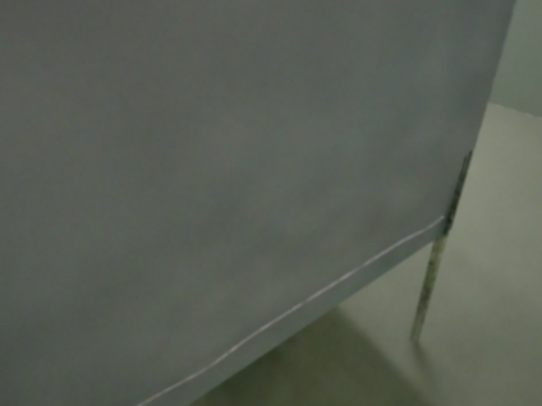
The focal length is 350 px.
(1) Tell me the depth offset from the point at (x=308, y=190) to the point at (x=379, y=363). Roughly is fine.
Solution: 82 cm.
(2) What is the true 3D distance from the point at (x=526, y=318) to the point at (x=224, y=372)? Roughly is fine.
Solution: 148 cm.
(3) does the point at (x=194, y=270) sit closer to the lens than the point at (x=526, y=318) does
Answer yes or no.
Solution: Yes.
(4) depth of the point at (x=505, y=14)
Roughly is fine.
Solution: 73 cm.
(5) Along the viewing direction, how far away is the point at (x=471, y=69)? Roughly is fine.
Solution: 75 cm.
